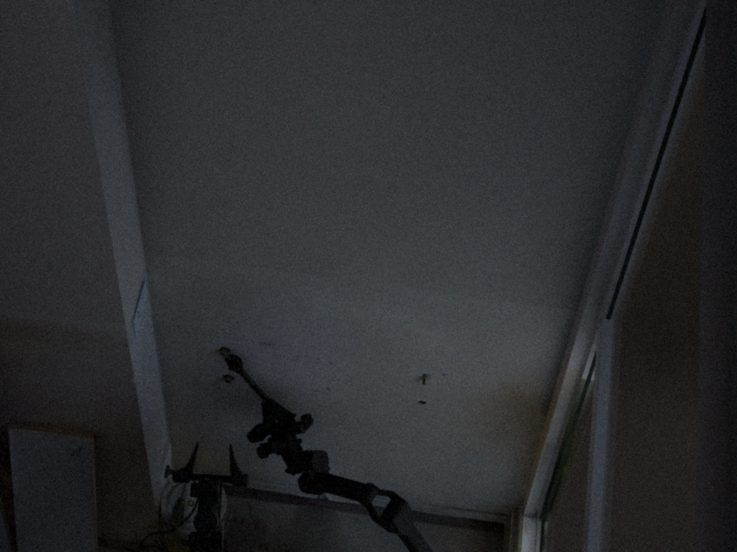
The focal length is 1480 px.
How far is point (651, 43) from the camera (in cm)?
266.4
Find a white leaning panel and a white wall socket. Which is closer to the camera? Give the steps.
White leaning panel: pixel (44, 472), depth ≈ 380.0 cm
White wall socket: pixel (139, 317), depth ≈ 342.6 cm
Compare the depths: 342.6 < 380.0
Closer: white wall socket
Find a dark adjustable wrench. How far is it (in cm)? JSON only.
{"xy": [237, 366], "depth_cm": 371.9}
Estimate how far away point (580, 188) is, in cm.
301.9
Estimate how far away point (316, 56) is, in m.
2.81
